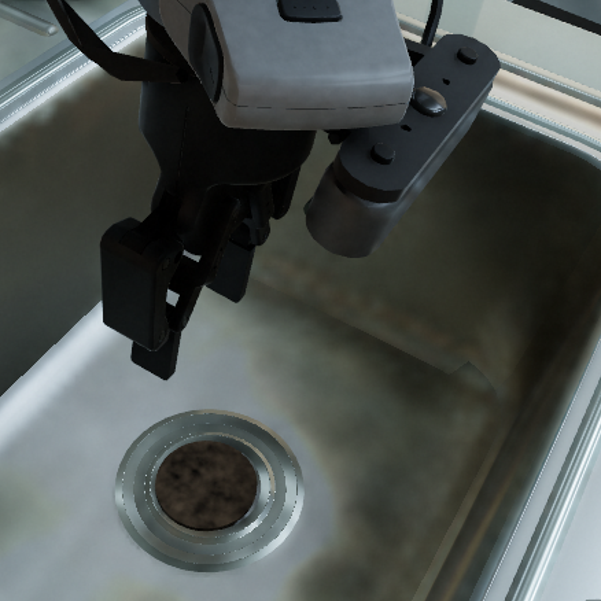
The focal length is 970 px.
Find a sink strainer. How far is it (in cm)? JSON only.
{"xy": [199, 502], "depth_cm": 53.3}
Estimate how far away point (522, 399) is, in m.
0.57
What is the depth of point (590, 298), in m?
0.50
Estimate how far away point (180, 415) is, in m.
0.57
